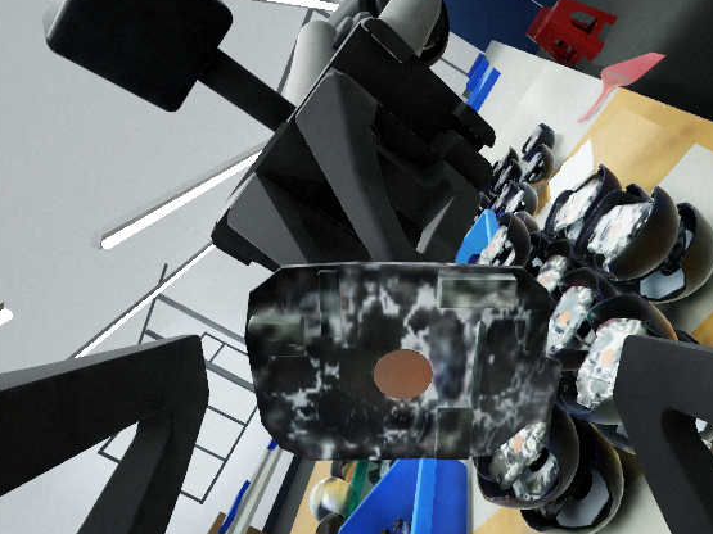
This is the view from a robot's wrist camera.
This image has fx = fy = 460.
<question>whats closer to the camera the point at x=339, y=167 or the circuit board at x=482, y=348
a. the circuit board at x=482, y=348
b. the point at x=339, y=167</question>
<answer>a. the circuit board at x=482, y=348</answer>
<question>Can you estimate how far the point at x=592, y=490 is from the circuit board at x=482, y=348?
a. 30.4 centimetres
b. 15.4 centimetres</question>
<answer>a. 30.4 centimetres</answer>
<question>Depth estimate for the point at x=144, y=415, please.
a. 6.7 centimetres
b. 0.7 centimetres
c. 1.4 centimetres
d. 3.1 centimetres</question>
<answer>a. 6.7 centimetres</answer>
<question>From this vantage point, how far off is the point at x=481, y=226?
a. 24.8 centimetres
b. 84.8 centimetres
c. 45.8 centimetres</question>
<answer>b. 84.8 centimetres</answer>
